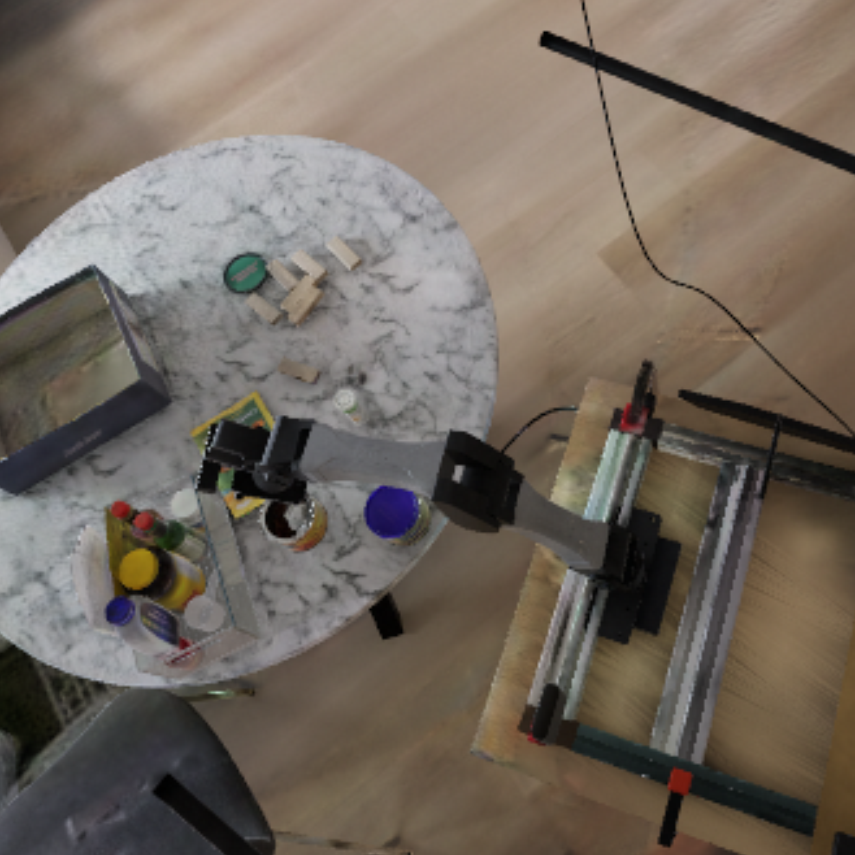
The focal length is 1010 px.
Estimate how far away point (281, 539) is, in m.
1.47
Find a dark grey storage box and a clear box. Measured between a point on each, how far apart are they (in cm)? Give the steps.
Dark grey storage box: pixel (9, 383), depth ~ 184.6 cm
Clear box: pixel (232, 591), depth ~ 151.4 cm
Offset across the image ~ 57.9 cm
Depth offset = 184.6 - 151.4 = 33.2 cm
Straight-line distance = sqrt(offset across the image**2 + depth offset**2) = sqrt(57.9**2 + 33.2**2) = 66.7 cm
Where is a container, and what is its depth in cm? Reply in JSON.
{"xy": [180, 573], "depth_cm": 151.9}
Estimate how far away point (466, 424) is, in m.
1.68
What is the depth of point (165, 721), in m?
1.79
